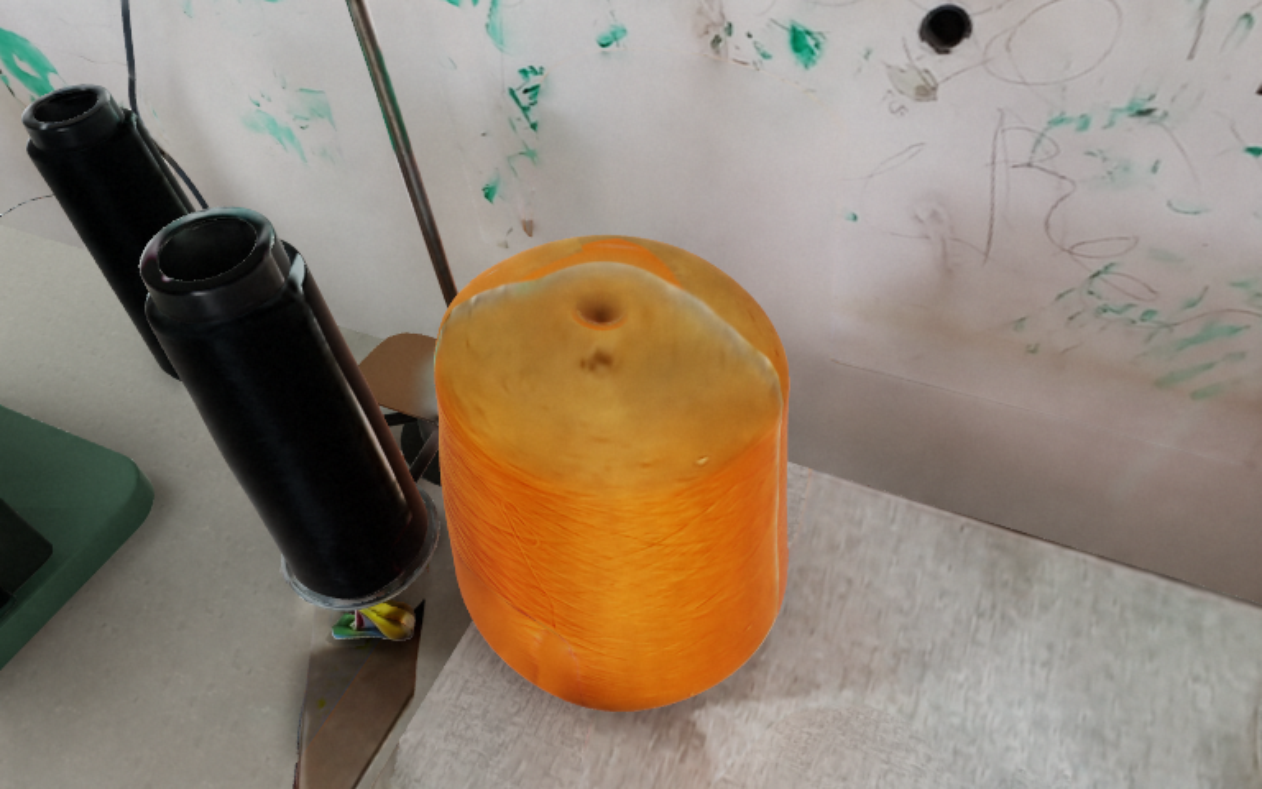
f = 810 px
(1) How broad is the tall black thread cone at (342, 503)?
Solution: 6.2 centimeters wide.
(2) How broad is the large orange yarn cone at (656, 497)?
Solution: 13.2 centimeters wide.
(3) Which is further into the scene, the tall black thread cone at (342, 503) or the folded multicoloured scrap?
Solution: That would be the folded multicoloured scrap.
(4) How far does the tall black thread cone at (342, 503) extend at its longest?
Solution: around 19.0 centimeters
